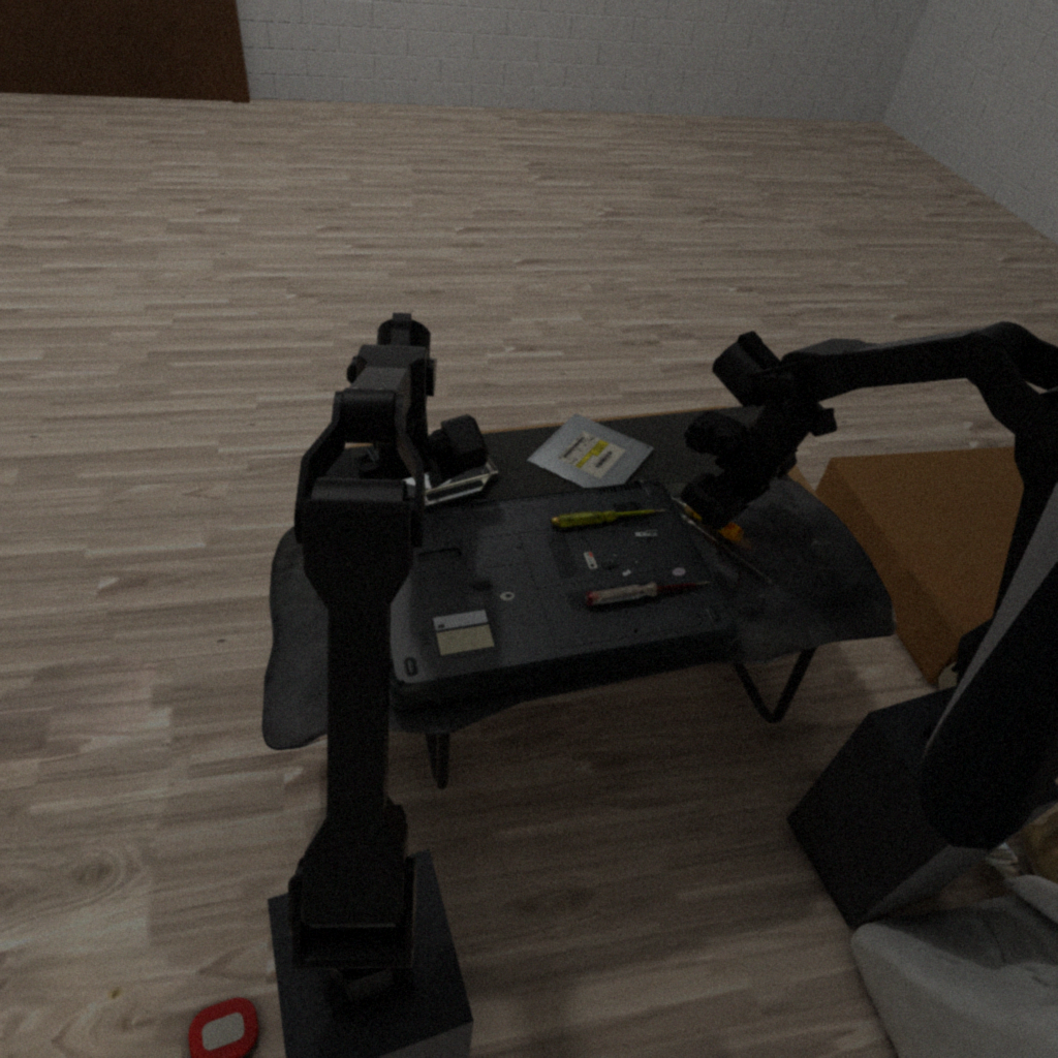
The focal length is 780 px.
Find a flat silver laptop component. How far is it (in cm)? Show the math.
Location: (610, 462)
Edges: (549, 438), (632, 474)
Size in the image = sqrt((632 - 549)^2 + (474 - 438)^2) = 90 px
True size: about 12.9 cm
Distance = focal length * true size / size in the image = 780 * 12.9 / 90 = 111.8 cm
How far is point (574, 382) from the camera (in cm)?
170.9
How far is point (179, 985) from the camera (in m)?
0.836
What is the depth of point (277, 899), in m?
0.660
